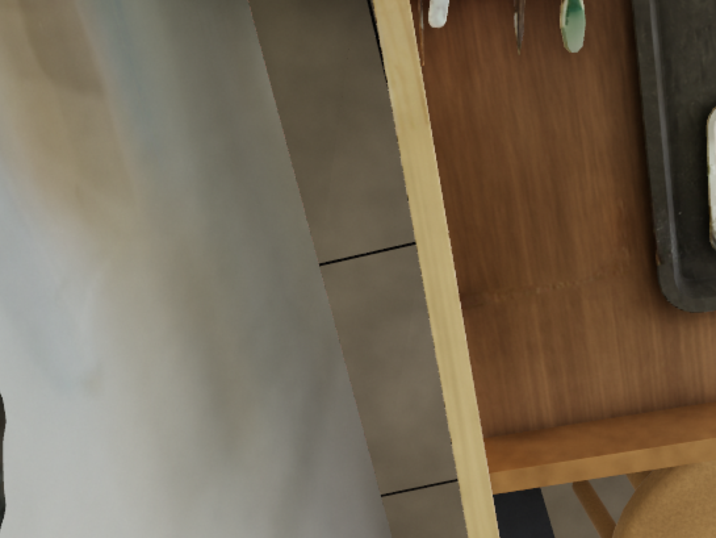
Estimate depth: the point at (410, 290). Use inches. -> I'd say 51.1 inches.
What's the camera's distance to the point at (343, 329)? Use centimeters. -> Roughly 132.1 centimeters from the viewpoint.
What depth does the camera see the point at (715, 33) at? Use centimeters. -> 47.8 centimeters, roughly.
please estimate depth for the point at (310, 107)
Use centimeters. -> It's roughly 123.2 centimeters from the lens.
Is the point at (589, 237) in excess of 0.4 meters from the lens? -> yep
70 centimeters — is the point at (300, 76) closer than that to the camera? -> nope
